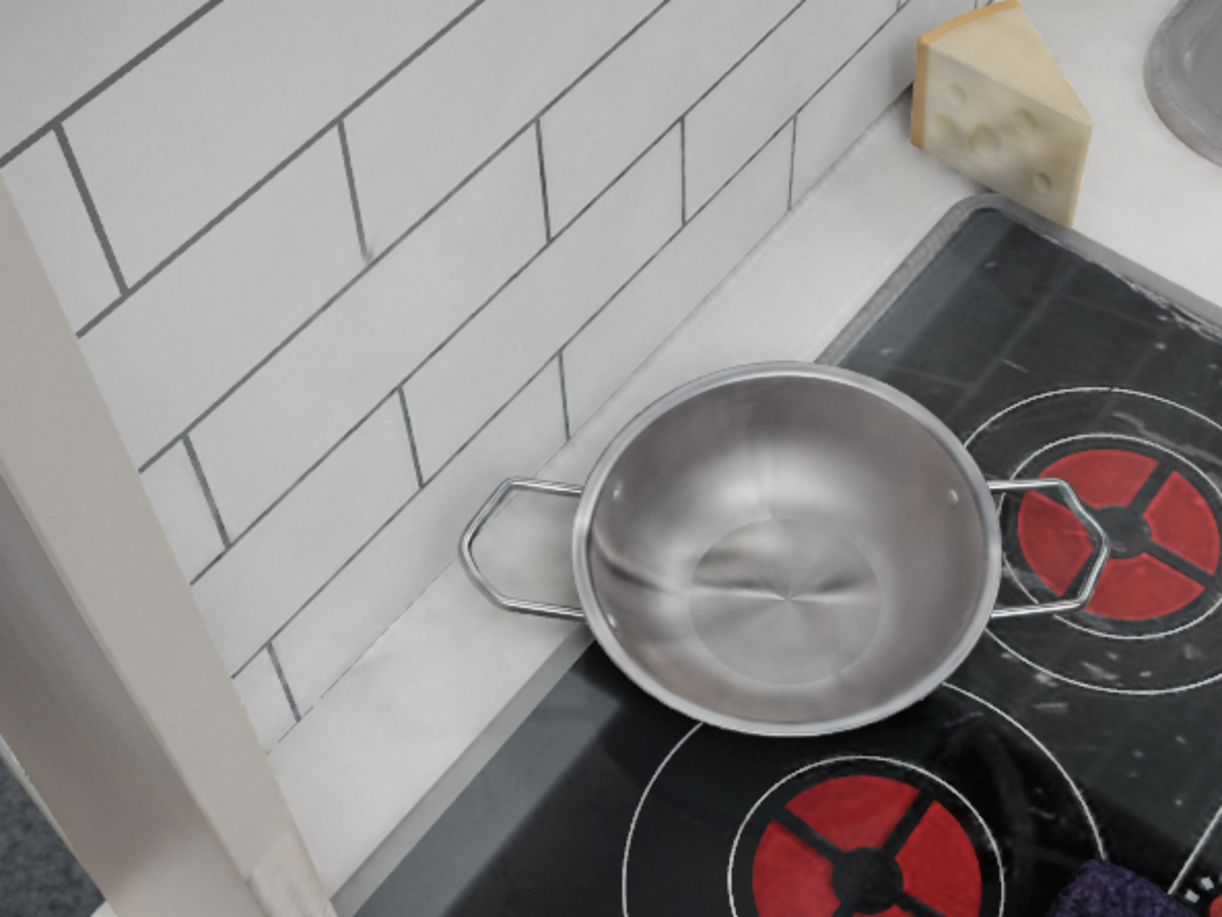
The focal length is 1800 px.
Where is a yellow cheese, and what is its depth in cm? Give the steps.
Location: (979, 91)
Edges: (970, 177), (1044, 41)
Size in the image = √((1044 − 970)² + (177 − 41)²) = 155 px
Real size ≈ 4.2 cm
Depth = focal length × real size ÷ size in the image = 1800 × 4.2 ÷ 155 = 48.8 cm
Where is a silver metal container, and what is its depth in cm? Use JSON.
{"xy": [716, 588], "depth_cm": 43.2}
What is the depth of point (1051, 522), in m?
0.449
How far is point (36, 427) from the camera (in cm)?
17.0
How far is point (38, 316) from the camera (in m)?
0.163
